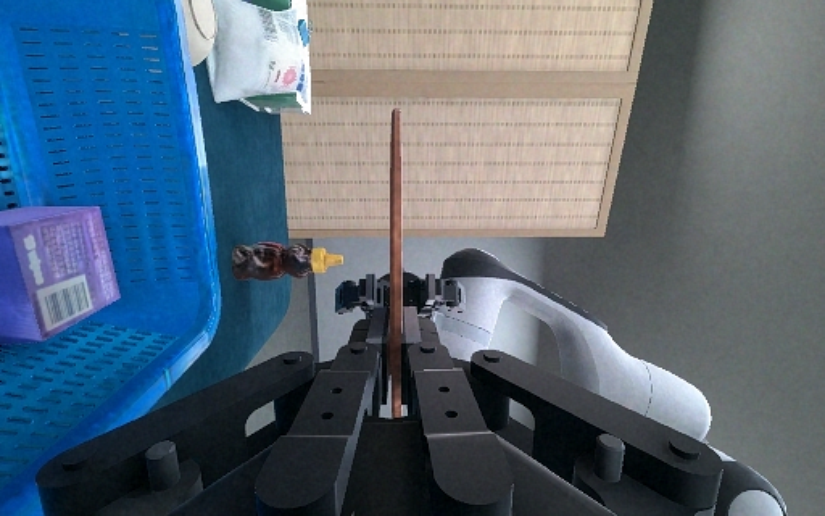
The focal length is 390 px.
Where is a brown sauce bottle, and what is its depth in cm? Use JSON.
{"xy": [298, 265], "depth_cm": 58.4}
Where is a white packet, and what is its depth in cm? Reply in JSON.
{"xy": [255, 49], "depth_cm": 51.8}
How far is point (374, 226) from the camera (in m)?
1.33
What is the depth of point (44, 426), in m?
0.19
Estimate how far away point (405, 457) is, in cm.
7.4
